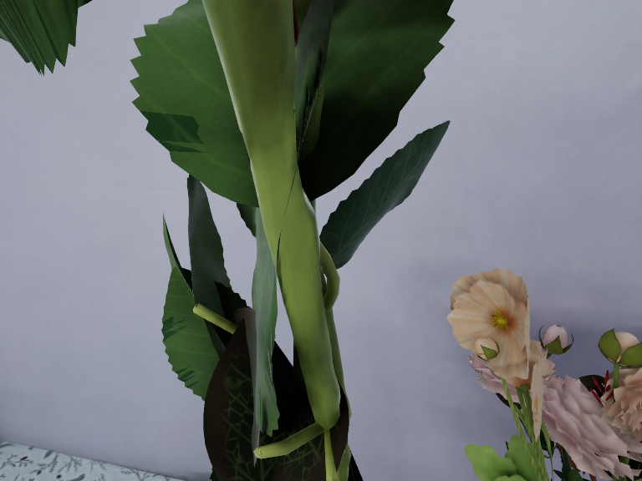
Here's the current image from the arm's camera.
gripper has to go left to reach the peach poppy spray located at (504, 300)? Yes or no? no
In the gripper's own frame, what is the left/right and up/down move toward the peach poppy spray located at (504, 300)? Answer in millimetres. right: 128 mm and down: 69 mm
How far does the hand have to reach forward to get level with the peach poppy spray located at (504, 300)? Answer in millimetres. 166 mm
